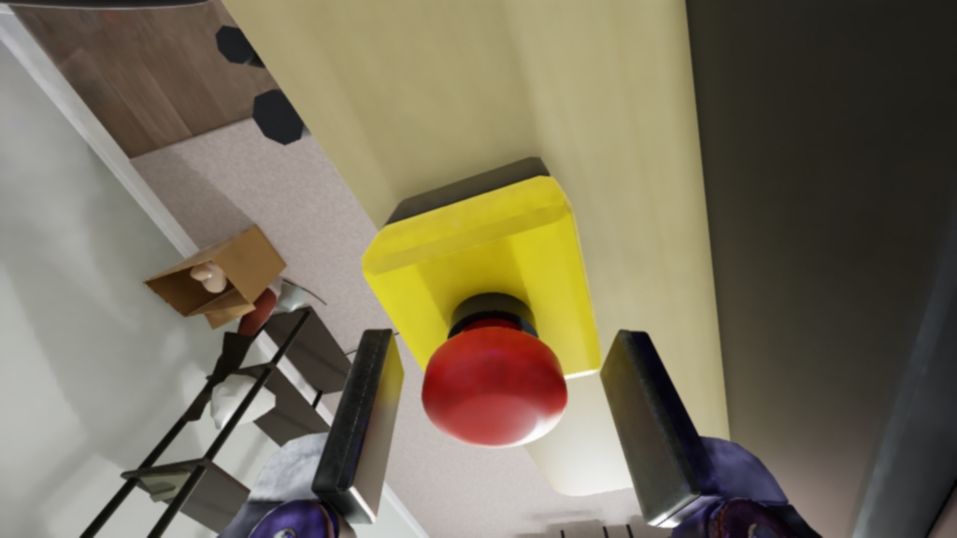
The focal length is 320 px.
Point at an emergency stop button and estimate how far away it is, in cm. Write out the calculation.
Position in the image: (460, 292)
Edge pixels: (404, 341), (587, 279)
Apparent size = sqrt((587 - 404)^2 + (341 - 279)^2) = 193 px
Real size ≈ 6.5 cm
Depth = focal length * real size / apparent size = 320 * 6.5 / 193 = 10.8 cm
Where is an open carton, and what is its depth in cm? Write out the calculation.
Position in the image: (228, 276)
Edge pixels: (201, 249), (238, 317)
Apparent size = sqrt((238 - 201)^2 + (317 - 249)^2) = 77 px
Real size ≈ 29.0 cm
Depth = focal length * real size / apparent size = 320 * 29.0 / 77 = 120.5 cm
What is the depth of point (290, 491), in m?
0.057
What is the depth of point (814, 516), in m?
0.151
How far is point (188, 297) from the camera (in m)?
1.266
